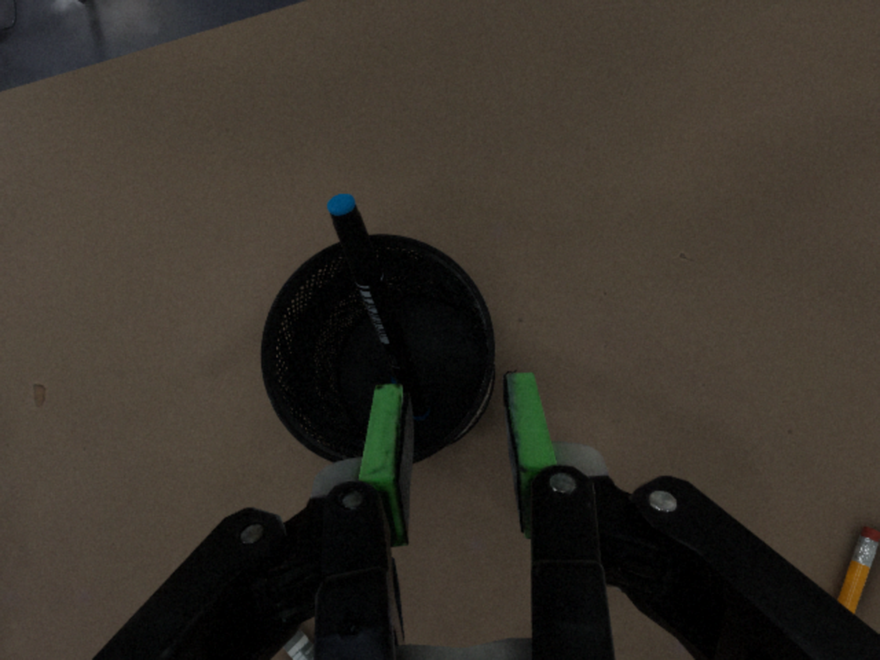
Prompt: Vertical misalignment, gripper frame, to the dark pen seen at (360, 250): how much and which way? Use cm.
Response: Up 2.7 centimeters.

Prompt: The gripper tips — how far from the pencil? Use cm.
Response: 22.1 centimeters.

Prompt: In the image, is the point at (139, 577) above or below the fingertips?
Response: Below.

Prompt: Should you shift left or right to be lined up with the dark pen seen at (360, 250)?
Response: Left.

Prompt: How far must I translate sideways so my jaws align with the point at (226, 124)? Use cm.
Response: Left 12.6 centimeters.

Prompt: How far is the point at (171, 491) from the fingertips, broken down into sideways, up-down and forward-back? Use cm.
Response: Left 14.4 centimeters, down 12.1 centimeters, forward 8.8 centimeters.

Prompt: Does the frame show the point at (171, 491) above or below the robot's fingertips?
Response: Below.

